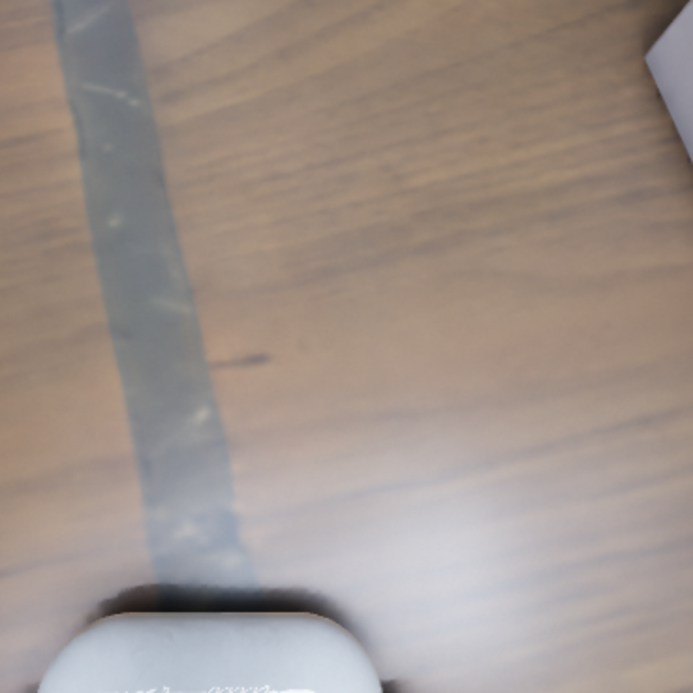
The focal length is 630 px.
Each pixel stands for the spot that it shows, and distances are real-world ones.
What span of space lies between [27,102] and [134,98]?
2.5 centimetres

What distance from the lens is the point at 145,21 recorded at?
15.3 cm

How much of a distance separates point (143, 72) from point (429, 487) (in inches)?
4.62

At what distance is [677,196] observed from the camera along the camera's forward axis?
0.15 metres

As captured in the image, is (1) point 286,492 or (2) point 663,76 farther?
(2) point 663,76

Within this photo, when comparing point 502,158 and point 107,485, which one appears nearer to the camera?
point 107,485

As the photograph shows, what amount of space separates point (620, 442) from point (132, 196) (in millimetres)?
121

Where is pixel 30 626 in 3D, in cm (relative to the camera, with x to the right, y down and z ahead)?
(-6.3, 5.6, 12.2)

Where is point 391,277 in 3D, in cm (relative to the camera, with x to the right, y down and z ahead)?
(1.0, -1.6, 14.4)

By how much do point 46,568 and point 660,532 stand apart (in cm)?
12.6

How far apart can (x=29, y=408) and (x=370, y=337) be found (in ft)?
0.25

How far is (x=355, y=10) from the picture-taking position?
0.16 m

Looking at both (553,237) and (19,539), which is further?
(553,237)

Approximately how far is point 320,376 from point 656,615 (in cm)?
8.3

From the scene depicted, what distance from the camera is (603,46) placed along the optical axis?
0.528 ft

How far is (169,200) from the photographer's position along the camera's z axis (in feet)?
0.47

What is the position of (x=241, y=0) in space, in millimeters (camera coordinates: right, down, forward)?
(-26, -86, 156)

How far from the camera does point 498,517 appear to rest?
13.4 cm

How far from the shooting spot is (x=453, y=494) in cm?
13.5

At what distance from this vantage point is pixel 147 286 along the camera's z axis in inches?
5.46

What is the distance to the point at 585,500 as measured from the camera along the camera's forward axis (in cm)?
13.7
